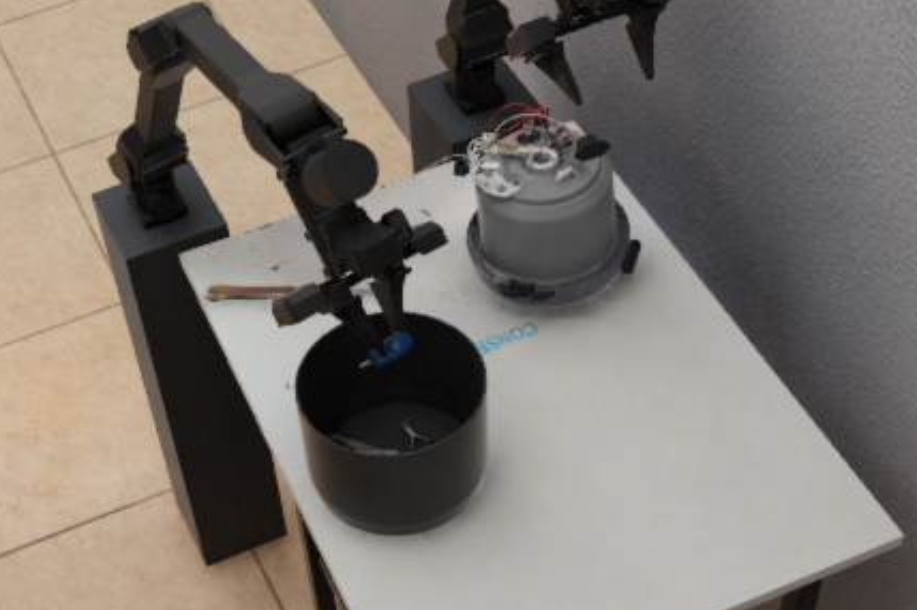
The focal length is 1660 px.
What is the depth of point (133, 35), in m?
1.796
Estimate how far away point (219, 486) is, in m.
2.519
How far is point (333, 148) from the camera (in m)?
1.562
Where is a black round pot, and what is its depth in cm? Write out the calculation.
Location: (451, 403)
Edge pixels: (302, 440), (488, 409)
Size in pixels = √((488 − 302)² + (440 − 409)²) = 189 px
Real size ≈ 19.9 cm
Distance = focal length × real size ÷ size in pixels = 1660 × 19.9 ÷ 189 = 174.8 cm
